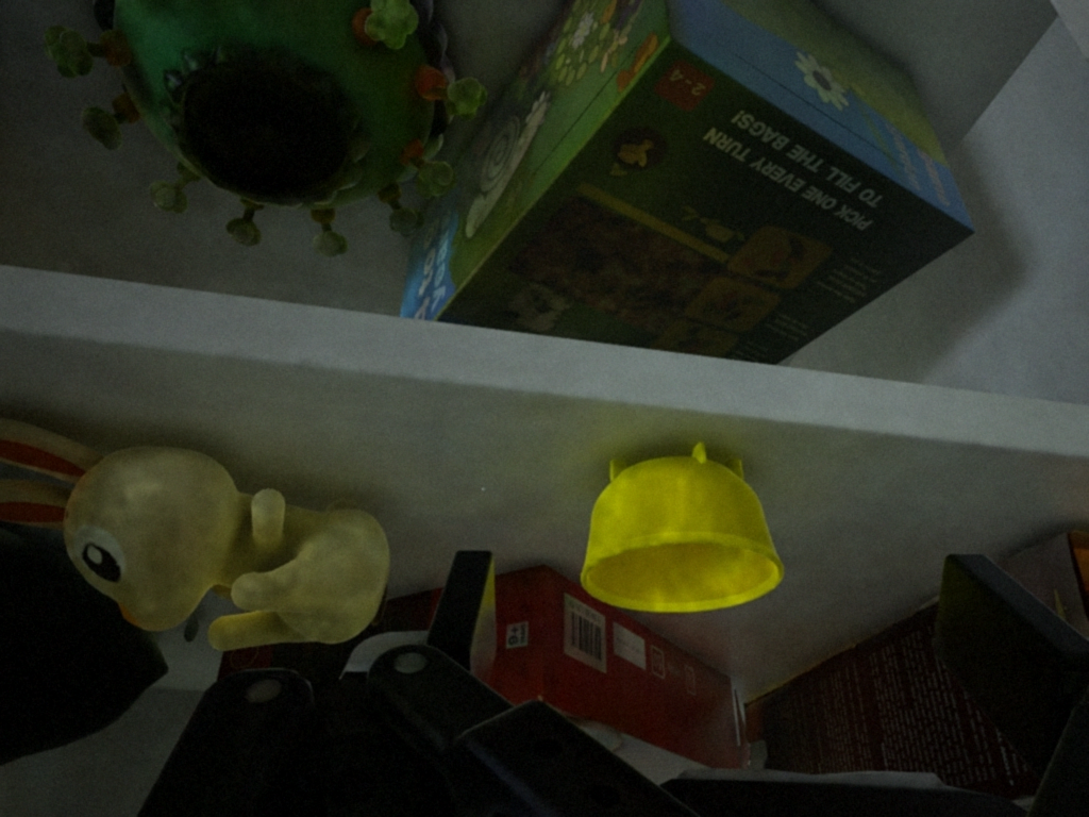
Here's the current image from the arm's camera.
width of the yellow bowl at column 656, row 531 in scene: 52 millimeters
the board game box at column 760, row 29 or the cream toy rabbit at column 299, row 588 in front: the cream toy rabbit
